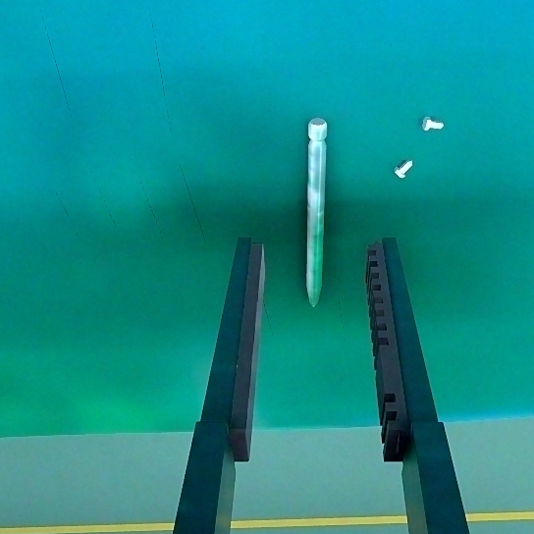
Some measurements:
Which way, and how far, should the hand shift sideways to be centered on pixel (147,298)? Answer in cm. Round it. Leave out the unit. Use signs: + is right.
Answer:
-6
Report the depth value at pixel (147,298). Answer in cm. Round it. Leave out the unit.
Answer:
19
How far left or right of the fingertips is pixel (427,334)? Answer in cm. Round it. Leave out the unit. Count right as positive.
Answer:
4
What's the approach distance from the fingertips to pixel (427,334)? Answer in cm. Round it. Leave out the unit.
Answer:
2
